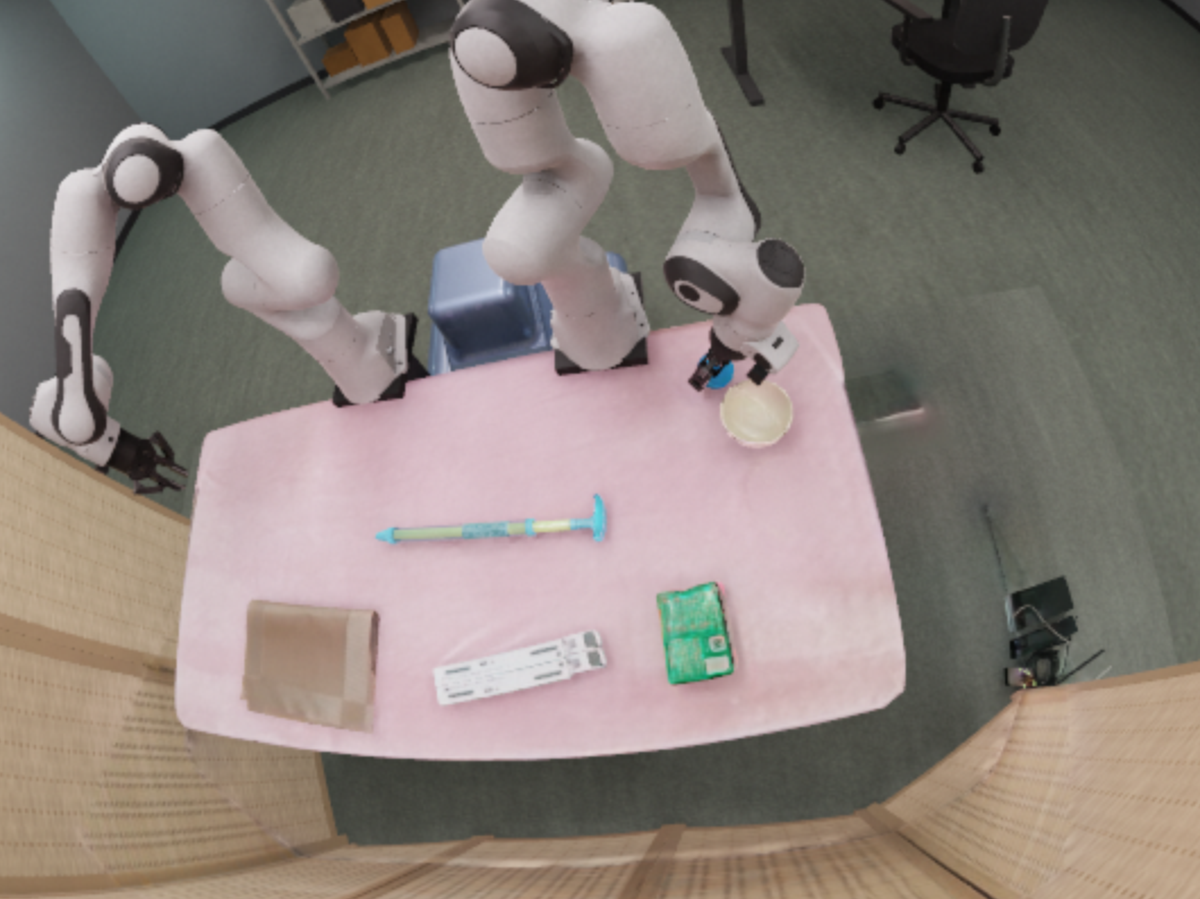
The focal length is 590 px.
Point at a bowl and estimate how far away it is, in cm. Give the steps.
Location: (743, 420)
Opposite edges: (720, 414), (792, 414)
Size in the image = 792 - 720 = 72 px
Actual size ≈ 11.9 cm
Distance = focal length × actual size / size in the image = 590 × 11.9 / 72 = 97.5 cm
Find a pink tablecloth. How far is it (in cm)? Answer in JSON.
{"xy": [329, 481], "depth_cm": 111.1}
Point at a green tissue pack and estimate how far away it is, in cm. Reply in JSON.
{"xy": [705, 621], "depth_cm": 78.7}
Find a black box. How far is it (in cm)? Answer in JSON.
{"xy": [1053, 598], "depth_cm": 123.5}
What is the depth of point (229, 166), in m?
0.711
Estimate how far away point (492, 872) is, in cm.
96.2
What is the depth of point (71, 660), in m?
0.811
